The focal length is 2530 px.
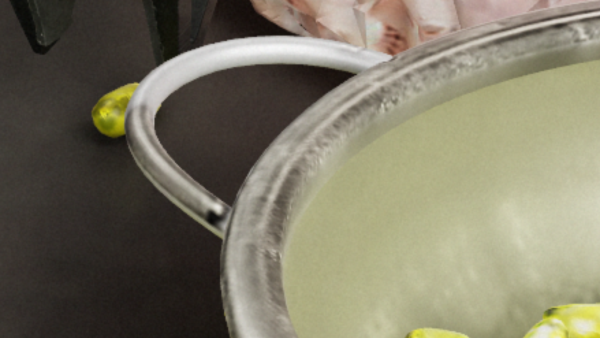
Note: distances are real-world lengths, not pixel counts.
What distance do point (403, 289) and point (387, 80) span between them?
43 mm

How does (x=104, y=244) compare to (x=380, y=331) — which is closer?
(x=380, y=331)

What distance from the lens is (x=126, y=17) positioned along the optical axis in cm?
69.4

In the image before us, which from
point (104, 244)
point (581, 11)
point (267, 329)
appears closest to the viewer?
point (267, 329)

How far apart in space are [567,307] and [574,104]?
4.3cm

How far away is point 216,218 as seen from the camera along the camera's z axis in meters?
0.45

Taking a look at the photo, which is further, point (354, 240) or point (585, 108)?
point (585, 108)

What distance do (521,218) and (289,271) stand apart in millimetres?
79

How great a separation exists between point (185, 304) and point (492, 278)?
8.5 centimetres

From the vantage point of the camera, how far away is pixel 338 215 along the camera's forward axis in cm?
48.3

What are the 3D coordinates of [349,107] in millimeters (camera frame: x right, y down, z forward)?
(9, -12, 479)

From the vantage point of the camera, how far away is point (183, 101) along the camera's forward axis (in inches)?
25.71

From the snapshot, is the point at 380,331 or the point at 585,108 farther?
the point at 585,108

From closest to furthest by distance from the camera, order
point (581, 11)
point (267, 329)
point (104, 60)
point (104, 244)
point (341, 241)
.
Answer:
point (267, 329) < point (341, 241) < point (581, 11) < point (104, 244) < point (104, 60)

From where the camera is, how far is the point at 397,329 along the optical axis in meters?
0.50

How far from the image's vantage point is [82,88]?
2.157 ft

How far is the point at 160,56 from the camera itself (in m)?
0.62

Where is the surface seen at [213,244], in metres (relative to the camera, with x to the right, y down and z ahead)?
(-0.020, 0.018, 0.593)

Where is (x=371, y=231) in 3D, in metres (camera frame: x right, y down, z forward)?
(0.014, 0.012, 0.496)

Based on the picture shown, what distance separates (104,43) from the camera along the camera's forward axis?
68.0 centimetres

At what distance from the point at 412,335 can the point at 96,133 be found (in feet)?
0.56

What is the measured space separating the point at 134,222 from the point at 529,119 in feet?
0.39

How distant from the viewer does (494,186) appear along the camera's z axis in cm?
52.1
